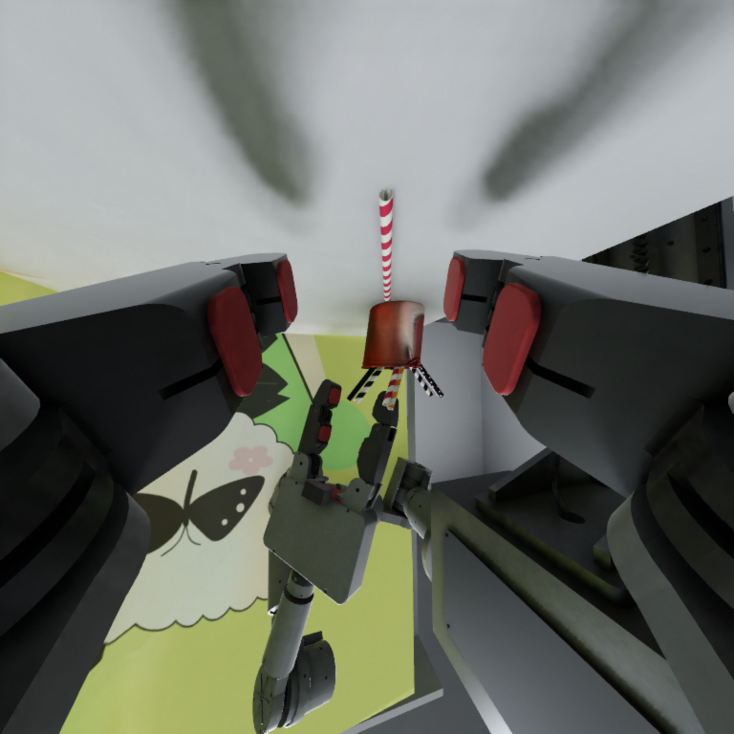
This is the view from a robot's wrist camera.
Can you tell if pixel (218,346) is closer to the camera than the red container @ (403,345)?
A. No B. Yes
B
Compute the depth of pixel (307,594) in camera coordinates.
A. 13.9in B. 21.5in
A
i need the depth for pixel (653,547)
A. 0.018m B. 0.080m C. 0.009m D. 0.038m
D
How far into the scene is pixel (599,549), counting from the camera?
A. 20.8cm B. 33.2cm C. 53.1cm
A
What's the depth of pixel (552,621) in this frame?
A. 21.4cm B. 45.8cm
A
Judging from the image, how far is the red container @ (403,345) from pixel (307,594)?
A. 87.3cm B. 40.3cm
B
